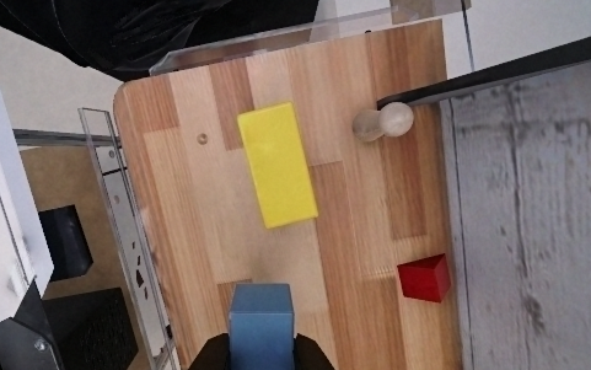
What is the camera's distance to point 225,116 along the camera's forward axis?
0.738ft

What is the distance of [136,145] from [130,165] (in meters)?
0.017

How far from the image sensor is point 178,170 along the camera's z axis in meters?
0.226

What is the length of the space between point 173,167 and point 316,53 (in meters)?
0.140

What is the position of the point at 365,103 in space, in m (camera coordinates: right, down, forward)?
(0.052, -0.061, 0.234)

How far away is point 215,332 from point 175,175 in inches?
5.52

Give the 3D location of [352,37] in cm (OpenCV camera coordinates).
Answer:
(4.0, -10.8, 22.7)

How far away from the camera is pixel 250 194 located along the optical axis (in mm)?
234

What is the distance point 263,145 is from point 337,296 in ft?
0.538

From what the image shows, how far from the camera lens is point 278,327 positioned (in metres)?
0.128

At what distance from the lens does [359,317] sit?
25.6 centimetres

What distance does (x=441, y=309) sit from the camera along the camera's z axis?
0.261 m

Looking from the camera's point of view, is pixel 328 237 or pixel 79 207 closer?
pixel 328 237

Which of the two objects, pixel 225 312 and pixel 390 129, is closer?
pixel 390 129

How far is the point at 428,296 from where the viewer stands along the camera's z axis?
24.3 cm

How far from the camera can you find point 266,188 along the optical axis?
0.488 feet

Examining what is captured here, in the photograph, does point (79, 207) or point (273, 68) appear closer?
point (273, 68)
